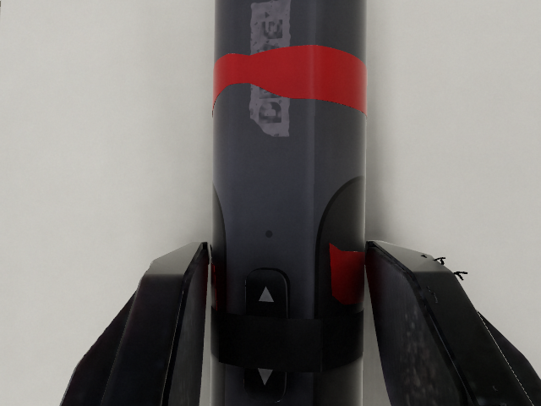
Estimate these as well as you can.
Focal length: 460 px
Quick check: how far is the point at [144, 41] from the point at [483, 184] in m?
0.116
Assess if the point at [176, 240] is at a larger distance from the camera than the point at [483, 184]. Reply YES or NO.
YES
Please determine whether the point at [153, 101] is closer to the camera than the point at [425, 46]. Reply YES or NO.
NO
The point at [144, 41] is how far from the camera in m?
0.156
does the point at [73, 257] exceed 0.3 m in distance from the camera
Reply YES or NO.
NO
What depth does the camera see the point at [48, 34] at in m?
0.166
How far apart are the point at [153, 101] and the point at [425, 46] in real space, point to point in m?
0.087
